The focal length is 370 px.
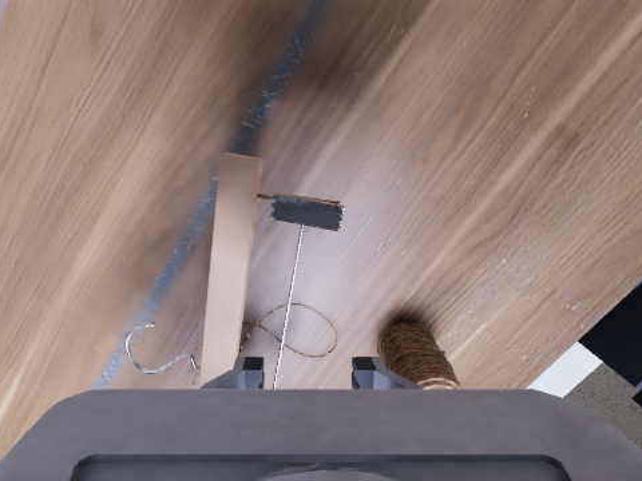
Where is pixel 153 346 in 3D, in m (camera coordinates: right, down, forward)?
(-0.215, 0.135, 0.453)

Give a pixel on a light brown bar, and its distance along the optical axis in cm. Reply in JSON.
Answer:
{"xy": [221, 358], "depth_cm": 29.0}

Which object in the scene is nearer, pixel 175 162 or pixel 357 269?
pixel 175 162

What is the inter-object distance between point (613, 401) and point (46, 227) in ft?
6.827

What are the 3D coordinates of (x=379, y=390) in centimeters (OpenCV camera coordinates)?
(2.3, 6.0, 14.9)

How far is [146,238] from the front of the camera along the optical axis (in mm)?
408

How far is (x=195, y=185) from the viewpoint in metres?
0.392

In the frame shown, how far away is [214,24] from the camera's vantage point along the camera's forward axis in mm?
346

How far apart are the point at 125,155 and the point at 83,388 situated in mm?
320

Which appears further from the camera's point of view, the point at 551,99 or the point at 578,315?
the point at 578,315

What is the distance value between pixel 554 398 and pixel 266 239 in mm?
317

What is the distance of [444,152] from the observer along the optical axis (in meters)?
0.400

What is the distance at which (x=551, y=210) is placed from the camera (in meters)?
0.428

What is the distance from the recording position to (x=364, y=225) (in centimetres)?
41.9

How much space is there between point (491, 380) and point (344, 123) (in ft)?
1.247

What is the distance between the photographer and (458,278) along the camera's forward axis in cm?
44.8

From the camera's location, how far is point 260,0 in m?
0.343
